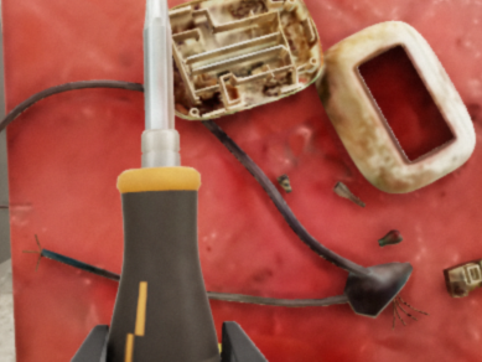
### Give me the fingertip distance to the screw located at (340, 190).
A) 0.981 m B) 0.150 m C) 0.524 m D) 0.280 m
B

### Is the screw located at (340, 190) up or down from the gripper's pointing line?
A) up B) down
B

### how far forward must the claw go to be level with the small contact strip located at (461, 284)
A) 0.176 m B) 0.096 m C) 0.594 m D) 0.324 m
B

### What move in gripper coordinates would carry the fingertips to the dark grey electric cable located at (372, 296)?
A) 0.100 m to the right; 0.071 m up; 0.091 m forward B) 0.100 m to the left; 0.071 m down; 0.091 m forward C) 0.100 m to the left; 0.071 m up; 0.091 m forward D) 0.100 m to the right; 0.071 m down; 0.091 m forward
D

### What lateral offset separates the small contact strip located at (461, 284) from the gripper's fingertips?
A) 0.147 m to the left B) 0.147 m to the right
B

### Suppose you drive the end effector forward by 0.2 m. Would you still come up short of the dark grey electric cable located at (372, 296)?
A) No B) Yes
A

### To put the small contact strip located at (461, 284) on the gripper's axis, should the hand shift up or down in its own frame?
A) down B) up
A

